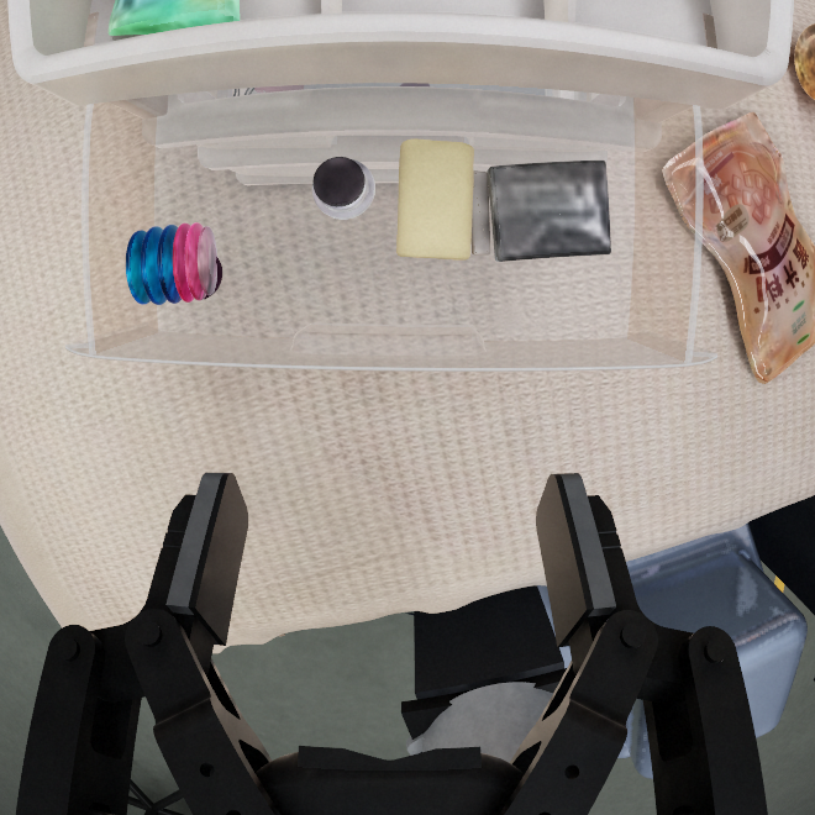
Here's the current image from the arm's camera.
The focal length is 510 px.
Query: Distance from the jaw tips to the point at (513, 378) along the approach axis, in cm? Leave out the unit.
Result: 17.5
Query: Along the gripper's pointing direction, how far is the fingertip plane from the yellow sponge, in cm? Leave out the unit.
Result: 9.2
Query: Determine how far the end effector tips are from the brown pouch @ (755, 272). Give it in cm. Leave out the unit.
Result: 31.8
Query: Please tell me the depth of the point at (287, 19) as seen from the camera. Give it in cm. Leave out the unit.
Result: 8.9
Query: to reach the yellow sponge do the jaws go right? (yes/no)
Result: yes
